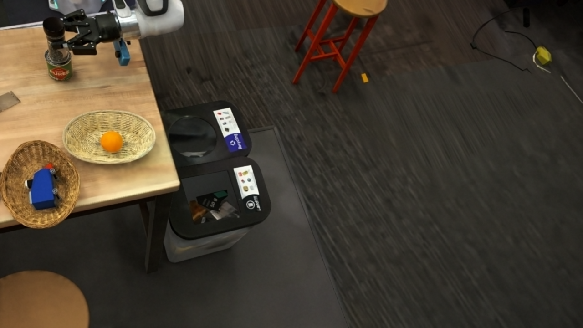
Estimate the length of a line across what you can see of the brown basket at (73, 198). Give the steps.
Actual size ≈ 21.1 cm
Edge pixels: (10, 156), (68, 214)
Size in pixels = √((68 - 10)² + (214 - 156)²) = 82 px
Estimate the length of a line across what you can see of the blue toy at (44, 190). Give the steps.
Actual size ≈ 9.7 cm
Edge pixels: (39, 170), (49, 208)
Size in pixels = √((49 - 39)² + (208 - 170)²) = 39 px
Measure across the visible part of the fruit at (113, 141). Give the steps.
Actual size ≈ 5.8 cm
Edge pixels: (100, 141), (122, 141)
Size in pixels = 122 - 100 = 22 px
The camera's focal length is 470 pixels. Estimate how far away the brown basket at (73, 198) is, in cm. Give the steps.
Depth = focal length · actual size / size in pixels = 470 · 21.1 / 82 = 120.9 cm
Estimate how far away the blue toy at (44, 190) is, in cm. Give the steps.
Depth = focal length · actual size / size in pixels = 470 · 9.7 / 39 = 116.9 cm
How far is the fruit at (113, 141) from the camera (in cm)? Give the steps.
Depth = focal length · actual size / size in pixels = 470 · 5.8 / 22 = 123.9 cm
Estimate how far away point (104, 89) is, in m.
1.392
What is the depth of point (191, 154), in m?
2.239
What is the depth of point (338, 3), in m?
2.328
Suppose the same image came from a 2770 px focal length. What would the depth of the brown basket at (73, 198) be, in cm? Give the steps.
Depth = focal length · actual size / size in pixels = 2770 · 21.1 / 82 = 712.8 cm
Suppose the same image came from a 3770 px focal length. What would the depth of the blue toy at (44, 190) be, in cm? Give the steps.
Depth = focal length · actual size / size in pixels = 3770 · 9.7 / 39 = 937.7 cm
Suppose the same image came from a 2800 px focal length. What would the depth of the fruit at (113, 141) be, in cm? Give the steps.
Depth = focal length · actual size / size in pixels = 2800 · 5.8 / 22 = 738.2 cm
